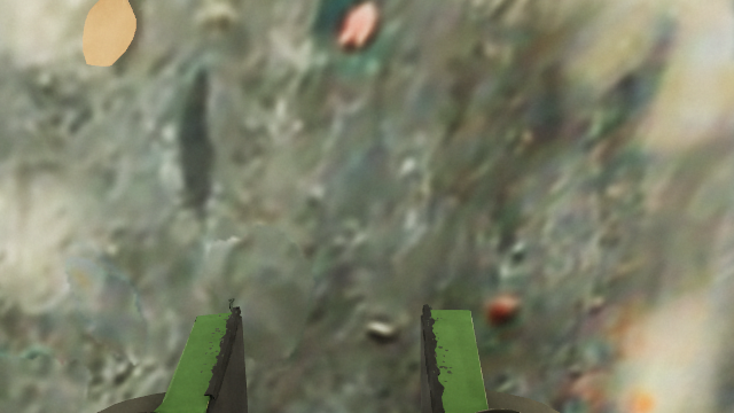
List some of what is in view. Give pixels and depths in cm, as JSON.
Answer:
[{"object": "wood chip", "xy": [104, 36], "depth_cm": 19.2}]

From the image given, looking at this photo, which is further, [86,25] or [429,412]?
[86,25]

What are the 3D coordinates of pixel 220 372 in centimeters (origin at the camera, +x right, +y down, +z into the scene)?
(-2.2, 2.5, 12.5)

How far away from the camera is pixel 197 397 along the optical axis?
0.117 metres

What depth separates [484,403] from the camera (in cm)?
11.9

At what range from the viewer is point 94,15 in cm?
18.9

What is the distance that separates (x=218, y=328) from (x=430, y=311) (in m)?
0.037

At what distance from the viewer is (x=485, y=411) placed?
0.110 m

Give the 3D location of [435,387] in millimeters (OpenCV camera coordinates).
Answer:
(10, 27, 122)

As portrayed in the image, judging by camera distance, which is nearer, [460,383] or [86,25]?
[460,383]

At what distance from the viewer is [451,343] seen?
13.6 cm

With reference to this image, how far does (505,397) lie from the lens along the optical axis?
124mm

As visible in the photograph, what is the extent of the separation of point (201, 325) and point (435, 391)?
0.153 feet

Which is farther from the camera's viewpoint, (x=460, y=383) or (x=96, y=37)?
(x=96, y=37)

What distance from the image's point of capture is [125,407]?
122 mm

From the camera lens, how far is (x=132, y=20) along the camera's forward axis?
0.190 meters
